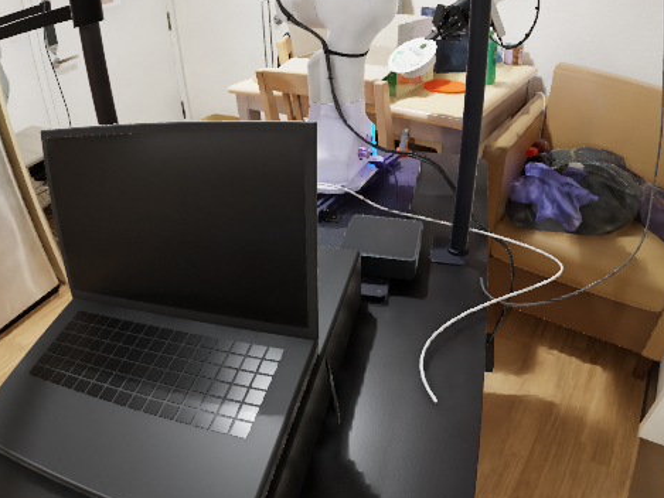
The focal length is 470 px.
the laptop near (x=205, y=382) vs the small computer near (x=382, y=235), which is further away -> the small computer
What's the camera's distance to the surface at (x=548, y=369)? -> 144.4 centimetres
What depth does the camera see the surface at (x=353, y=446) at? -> 48.5 centimetres
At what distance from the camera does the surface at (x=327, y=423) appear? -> 51.2 centimetres
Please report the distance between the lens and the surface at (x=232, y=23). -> 265.2 centimetres
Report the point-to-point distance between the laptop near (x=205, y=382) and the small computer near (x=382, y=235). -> 39.1 centimetres
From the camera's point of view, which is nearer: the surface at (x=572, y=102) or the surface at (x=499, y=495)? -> the surface at (x=499, y=495)
